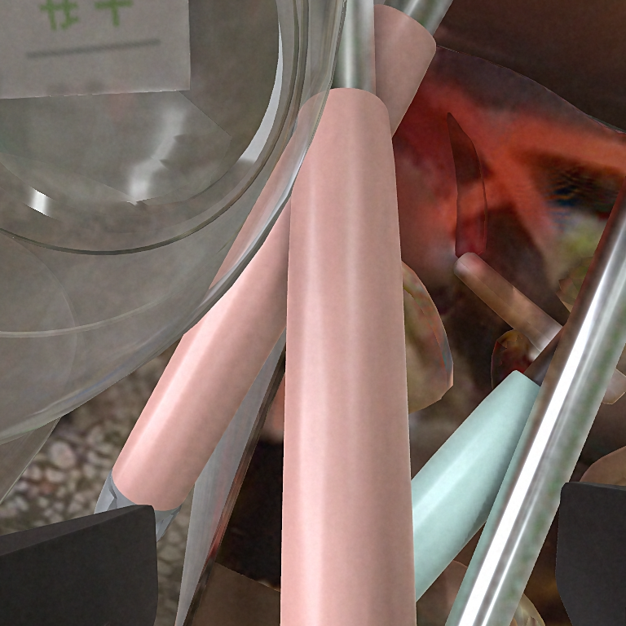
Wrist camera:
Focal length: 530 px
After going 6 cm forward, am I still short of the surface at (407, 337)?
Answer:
Yes.
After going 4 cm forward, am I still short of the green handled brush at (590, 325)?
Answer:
Yes.
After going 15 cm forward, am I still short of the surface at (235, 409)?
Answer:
No.
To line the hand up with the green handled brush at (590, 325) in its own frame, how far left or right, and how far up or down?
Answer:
6.9 cm right, then 1.6 cm up.
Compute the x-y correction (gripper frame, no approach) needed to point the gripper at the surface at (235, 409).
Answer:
2.9 cm left, then 1.3 cm down.
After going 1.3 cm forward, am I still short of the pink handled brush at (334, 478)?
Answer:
Yes.
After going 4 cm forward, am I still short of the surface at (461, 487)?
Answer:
Yes.
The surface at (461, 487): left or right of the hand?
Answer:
Right!
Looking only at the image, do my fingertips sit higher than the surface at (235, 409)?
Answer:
No.
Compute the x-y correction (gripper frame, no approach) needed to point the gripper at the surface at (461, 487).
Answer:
4.0 cm right, then 3.6 cm down.
